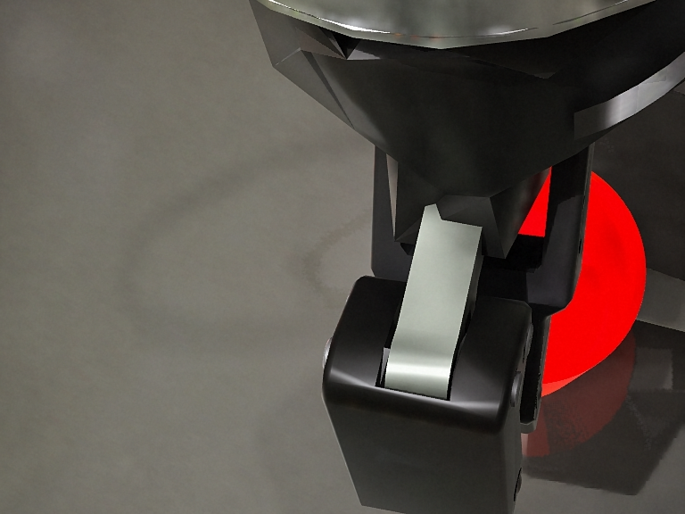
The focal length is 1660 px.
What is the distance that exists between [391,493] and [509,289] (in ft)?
0.127

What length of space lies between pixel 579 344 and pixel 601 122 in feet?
0.665

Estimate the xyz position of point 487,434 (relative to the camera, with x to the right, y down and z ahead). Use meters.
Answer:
(0.020, 0.025, 0.233)

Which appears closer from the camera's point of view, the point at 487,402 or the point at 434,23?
the point at 434,23

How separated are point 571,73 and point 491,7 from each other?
0.126ft

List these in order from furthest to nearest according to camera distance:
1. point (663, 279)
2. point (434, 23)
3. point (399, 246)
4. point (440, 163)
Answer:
point (663, 279) > point (399, 246) > point (440, 163) > point (434, 23)

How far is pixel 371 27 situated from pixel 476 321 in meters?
0.075

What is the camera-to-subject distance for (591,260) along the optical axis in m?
0.418

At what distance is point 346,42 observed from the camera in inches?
8.06

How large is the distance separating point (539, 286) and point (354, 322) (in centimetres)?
4.5

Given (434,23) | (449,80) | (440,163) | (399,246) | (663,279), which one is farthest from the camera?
(663,279)

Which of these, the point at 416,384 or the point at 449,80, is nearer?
the point at 449,80

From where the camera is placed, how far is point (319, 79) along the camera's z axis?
0.226 meters

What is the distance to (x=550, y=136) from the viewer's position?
219 millimetres

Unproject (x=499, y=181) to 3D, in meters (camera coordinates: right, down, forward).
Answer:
(0.022, -0.011, 0.232)

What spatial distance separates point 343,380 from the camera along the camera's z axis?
0.235 meters

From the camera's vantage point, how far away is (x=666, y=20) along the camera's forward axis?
211 mm

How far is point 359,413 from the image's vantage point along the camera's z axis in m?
0.238

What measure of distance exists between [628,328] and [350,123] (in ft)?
0.531

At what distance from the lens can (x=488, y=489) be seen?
25.7 centimetres

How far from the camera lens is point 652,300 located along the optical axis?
38.3 centimetres

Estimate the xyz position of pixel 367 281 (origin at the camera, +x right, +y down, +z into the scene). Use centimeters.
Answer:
(0.4, 0.4, 24.6)
